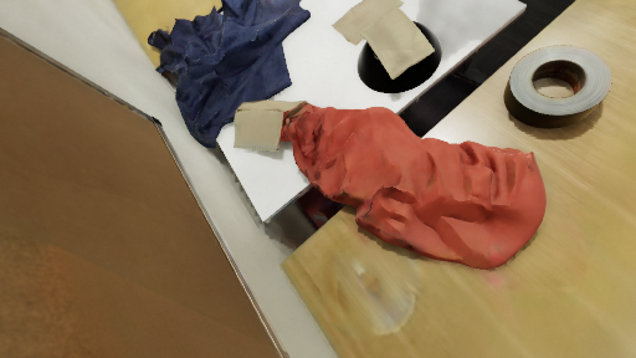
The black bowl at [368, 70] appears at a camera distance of 67.6 centimetres.
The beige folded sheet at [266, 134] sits 71.9 centimetres from the camera.
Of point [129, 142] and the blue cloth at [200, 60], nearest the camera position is point [129, 142].
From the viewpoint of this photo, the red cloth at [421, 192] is 50.8 centimetres away.
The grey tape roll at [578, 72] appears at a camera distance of 50.8 centimetres.
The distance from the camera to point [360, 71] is 70.2 centimetres.
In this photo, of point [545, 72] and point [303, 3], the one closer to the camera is point [545, 72].
